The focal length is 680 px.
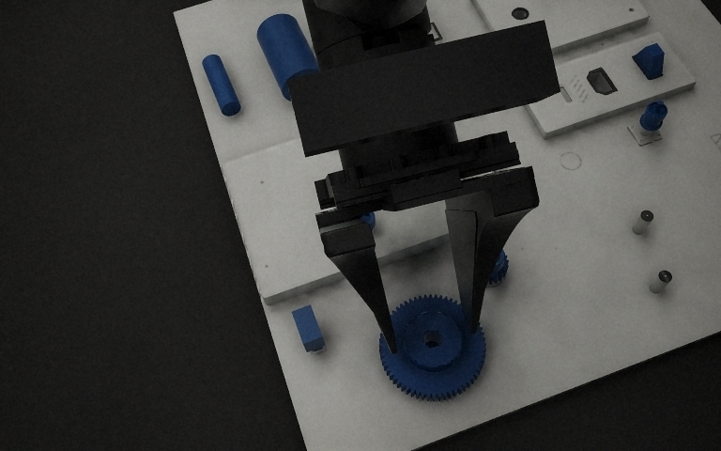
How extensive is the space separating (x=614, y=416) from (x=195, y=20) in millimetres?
419

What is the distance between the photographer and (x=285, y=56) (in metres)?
0.478

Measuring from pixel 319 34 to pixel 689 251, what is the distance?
0.273 metres

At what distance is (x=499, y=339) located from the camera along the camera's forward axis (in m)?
0.407

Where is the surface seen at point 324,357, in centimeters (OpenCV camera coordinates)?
(-2.2, 7.9, 40.9)

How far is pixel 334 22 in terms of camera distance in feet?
0.987

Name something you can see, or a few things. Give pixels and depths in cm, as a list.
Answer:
- thin blue rod (225, 88): 49.1 cm
- large blue gear (466, 362): 39.2 cm
- blue stepped cylinder (659, 111): 44.3 cm
- blue block (305, 320): 39.2 cm

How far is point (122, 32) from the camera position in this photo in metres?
0.552

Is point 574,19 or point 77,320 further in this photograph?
point 574,19

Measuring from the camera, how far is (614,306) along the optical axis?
41.2cm

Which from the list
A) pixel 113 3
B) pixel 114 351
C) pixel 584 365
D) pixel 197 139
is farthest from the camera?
pixel 113 3

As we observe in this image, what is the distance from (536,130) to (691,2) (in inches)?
6.77

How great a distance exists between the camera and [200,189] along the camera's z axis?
0.478 metres

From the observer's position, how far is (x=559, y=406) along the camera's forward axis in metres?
0.393

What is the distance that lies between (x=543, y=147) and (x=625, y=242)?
3.38 inches

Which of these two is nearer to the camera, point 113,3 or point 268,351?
point 268,351

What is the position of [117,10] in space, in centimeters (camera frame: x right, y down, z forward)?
(-20.1, -17.8, 56.4)

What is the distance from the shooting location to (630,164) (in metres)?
0.456
